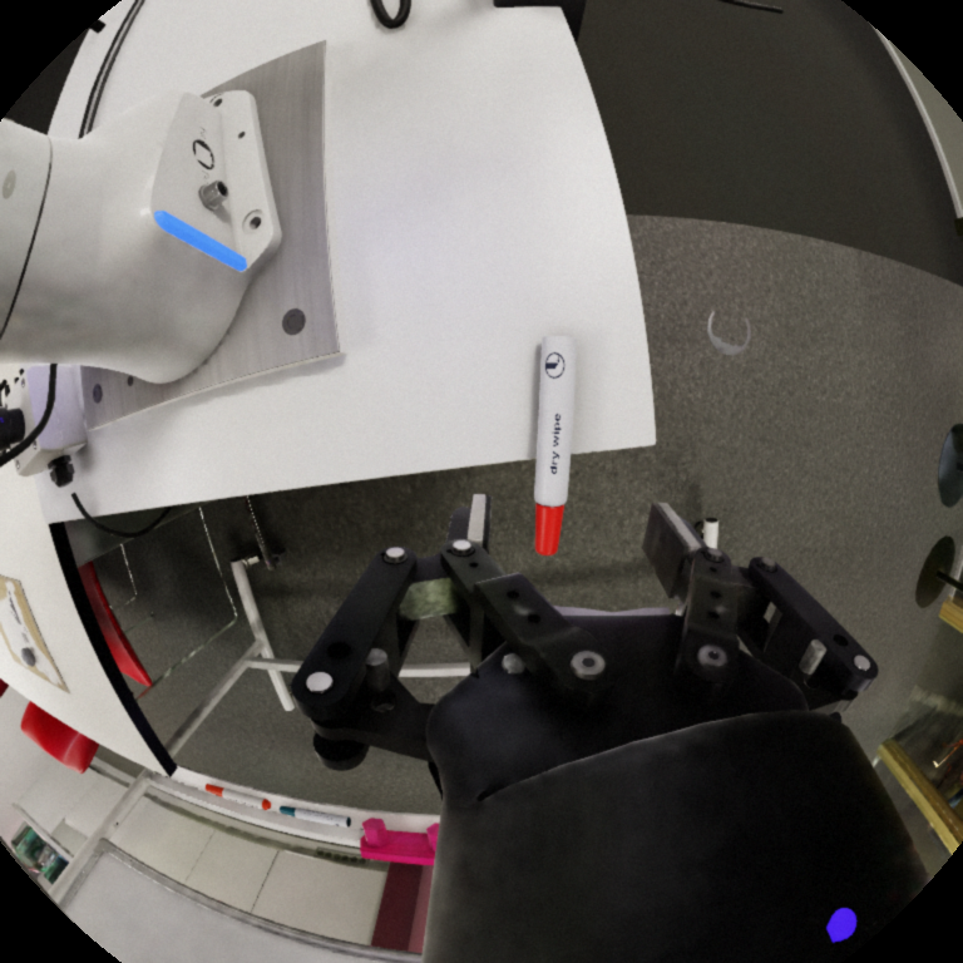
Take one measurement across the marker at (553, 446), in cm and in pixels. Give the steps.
Actual size ≈ 9.0 cm
Edges: (551, 506), (559, 336)
Size in the image = √((559 - 551)² + (506 - 336)²) = 170 px
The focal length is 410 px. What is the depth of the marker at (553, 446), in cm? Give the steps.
Distance = focal length · actual size / size in the image = 410 · 9.0 / 170 = 21.7 cm
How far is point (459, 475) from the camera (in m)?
1.01
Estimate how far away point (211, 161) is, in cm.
15.9
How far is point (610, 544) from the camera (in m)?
1.03
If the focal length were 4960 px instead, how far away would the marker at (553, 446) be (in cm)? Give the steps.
Distance = focal length · actual size / size in the image = 4960 · 9.0 / 170 = 262.6 cm
